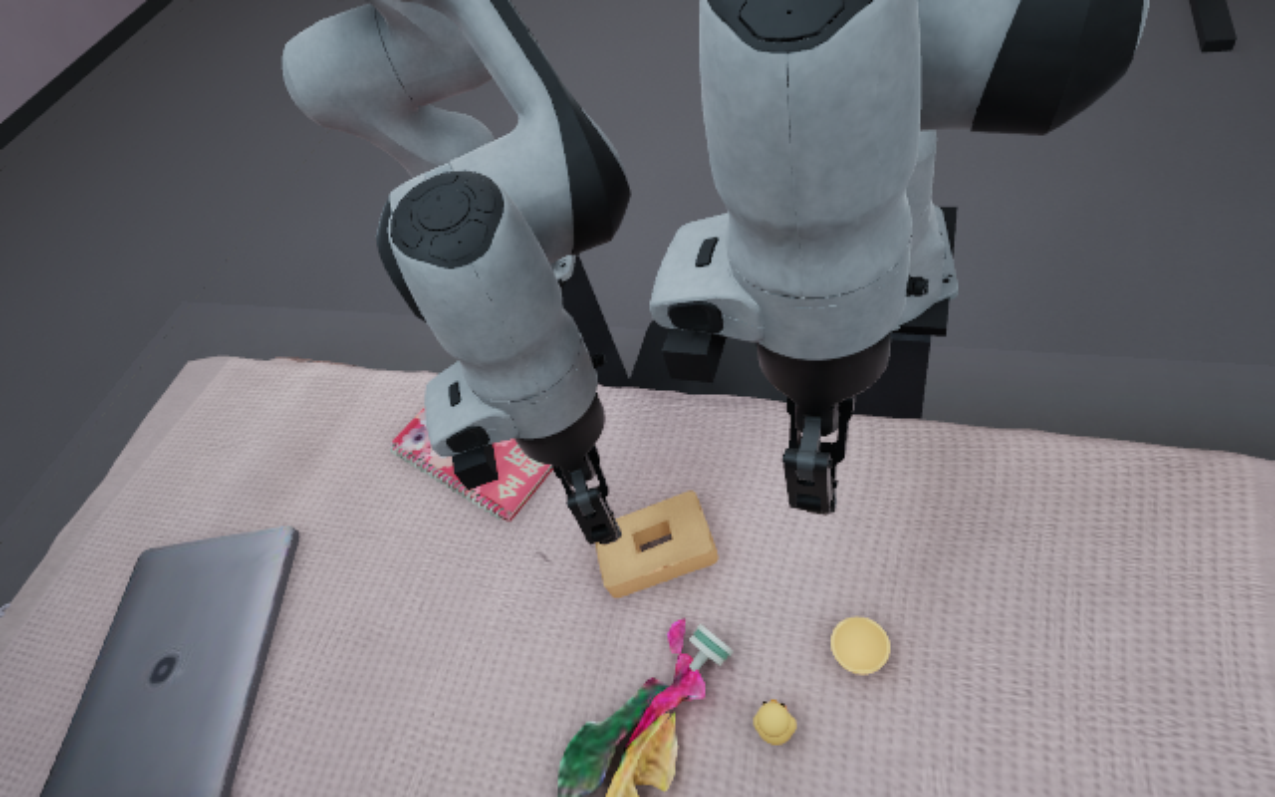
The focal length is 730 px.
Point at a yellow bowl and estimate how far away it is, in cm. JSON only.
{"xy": [869, 642], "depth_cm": 64.8}
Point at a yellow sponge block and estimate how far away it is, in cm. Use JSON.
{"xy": [690, 521], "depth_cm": 73.1}
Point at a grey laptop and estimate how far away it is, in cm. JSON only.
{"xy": [138, 744], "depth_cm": 74.5}
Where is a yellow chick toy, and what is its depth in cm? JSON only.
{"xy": [773, 728], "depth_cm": 59.2}
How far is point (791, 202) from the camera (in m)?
0.290
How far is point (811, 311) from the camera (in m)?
0.339
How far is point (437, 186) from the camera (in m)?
0.432
